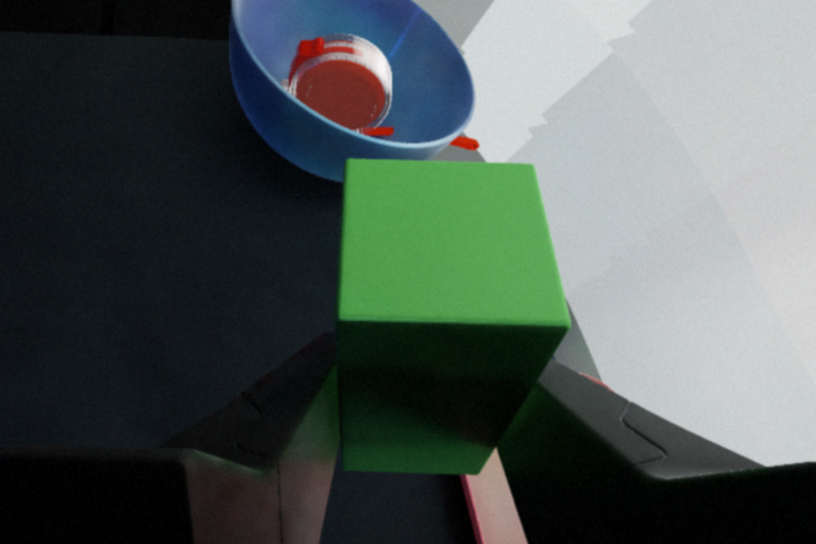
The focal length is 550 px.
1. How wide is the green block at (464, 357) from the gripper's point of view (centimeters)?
About 2.8 cm
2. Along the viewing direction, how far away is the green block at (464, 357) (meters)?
About 0.072 m
